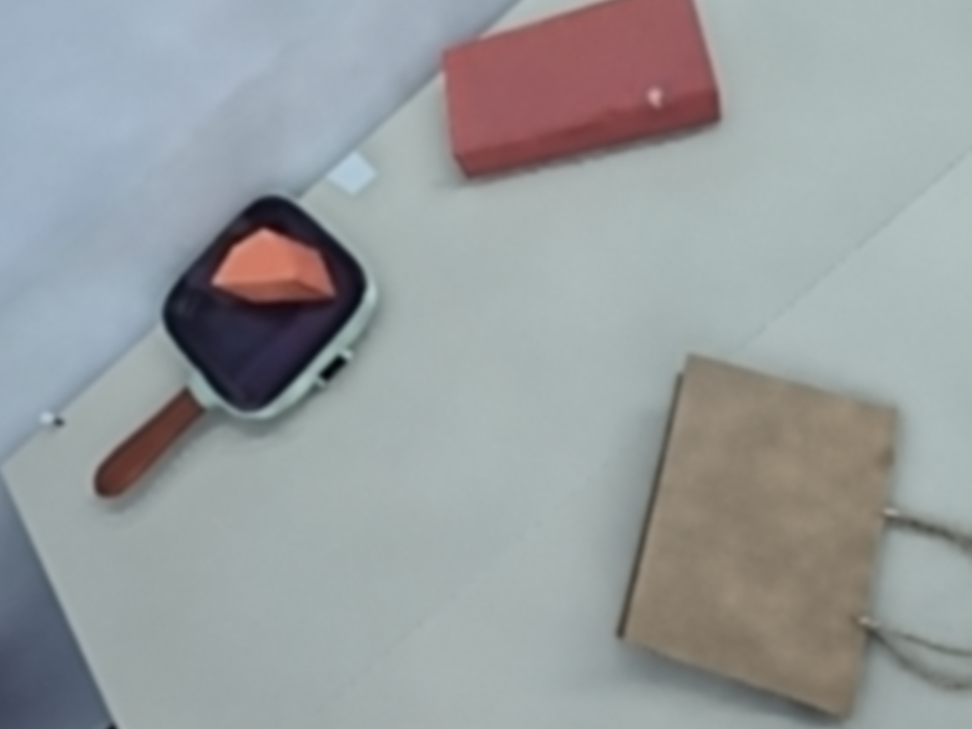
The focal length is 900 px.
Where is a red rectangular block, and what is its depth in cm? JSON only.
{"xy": [624, 66], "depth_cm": 77.7}
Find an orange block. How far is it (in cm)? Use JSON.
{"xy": [300, 273], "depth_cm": 80.2}
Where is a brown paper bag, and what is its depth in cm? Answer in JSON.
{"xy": [753, 491], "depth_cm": 61.6}
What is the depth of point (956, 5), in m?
0.741
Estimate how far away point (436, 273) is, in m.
0.831
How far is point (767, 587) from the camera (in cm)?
59.7
